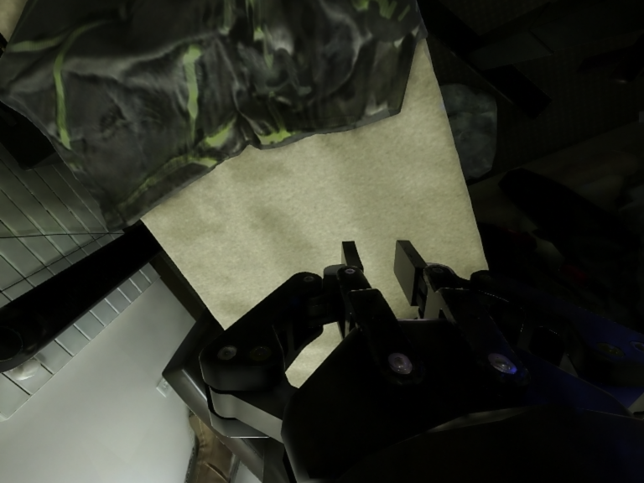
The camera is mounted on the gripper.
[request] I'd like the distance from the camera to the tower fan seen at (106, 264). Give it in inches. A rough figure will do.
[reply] 37
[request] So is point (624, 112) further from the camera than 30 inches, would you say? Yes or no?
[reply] yes
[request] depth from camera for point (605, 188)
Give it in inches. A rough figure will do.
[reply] 32
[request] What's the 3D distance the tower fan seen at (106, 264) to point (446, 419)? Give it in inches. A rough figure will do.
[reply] 45
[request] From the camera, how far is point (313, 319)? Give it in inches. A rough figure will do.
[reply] 5
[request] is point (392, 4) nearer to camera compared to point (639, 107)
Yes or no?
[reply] yes
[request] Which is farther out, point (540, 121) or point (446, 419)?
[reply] point (540, 121)
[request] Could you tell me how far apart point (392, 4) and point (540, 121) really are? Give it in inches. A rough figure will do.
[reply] 51
